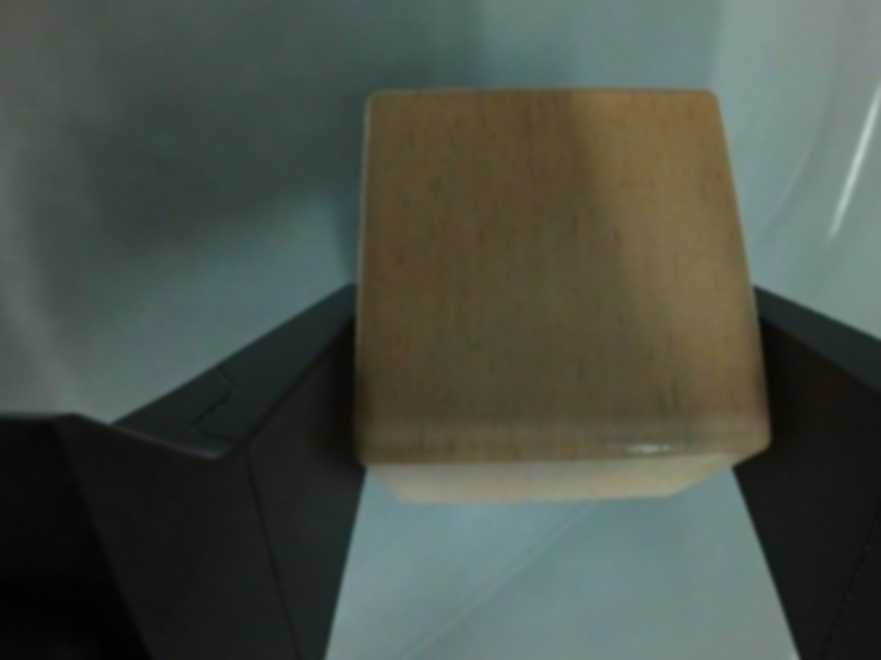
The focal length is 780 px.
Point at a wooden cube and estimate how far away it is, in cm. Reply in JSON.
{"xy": [586, 350], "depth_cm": 8.2}
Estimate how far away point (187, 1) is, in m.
0.099
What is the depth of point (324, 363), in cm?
7.9
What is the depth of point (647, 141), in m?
0.091
